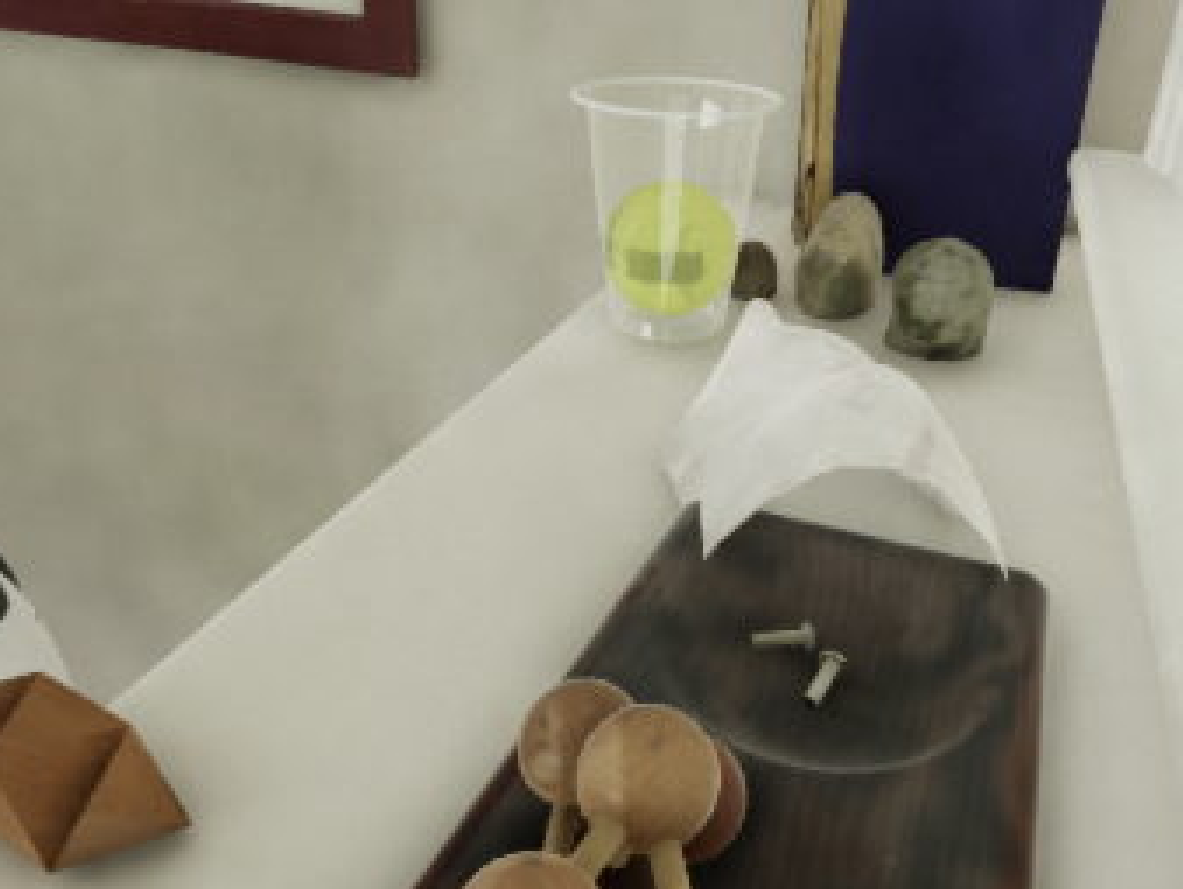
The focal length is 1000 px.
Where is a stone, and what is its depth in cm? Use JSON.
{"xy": [943, 288], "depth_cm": 44.6}
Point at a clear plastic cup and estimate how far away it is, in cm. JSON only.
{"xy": [656, 194], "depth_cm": 43.6}
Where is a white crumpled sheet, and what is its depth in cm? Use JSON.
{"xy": [803, 425], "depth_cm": 29.2}
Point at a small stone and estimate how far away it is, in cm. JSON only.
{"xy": [852, 257], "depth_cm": 50.1}
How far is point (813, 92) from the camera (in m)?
0.558
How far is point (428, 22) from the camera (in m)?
0.744
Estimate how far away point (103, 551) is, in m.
1.078
